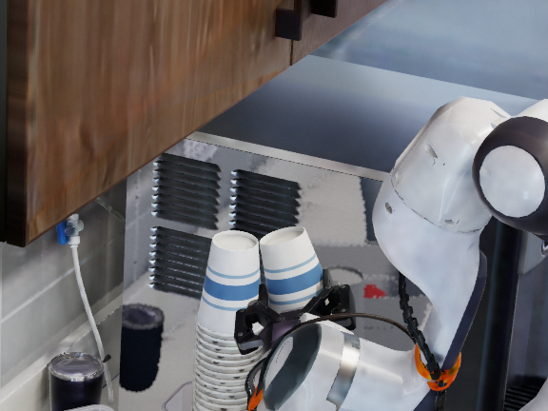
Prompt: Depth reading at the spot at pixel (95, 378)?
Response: 8.8 feet

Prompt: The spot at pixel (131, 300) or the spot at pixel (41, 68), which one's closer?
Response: The spot at pixel (41, 68)

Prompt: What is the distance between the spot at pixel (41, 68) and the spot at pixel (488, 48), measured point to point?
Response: 4.0 feet

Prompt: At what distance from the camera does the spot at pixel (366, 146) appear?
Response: 8.5 feet

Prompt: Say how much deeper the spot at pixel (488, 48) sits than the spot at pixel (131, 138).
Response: 3.0 feet

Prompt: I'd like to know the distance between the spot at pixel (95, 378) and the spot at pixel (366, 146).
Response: 1.6 feet

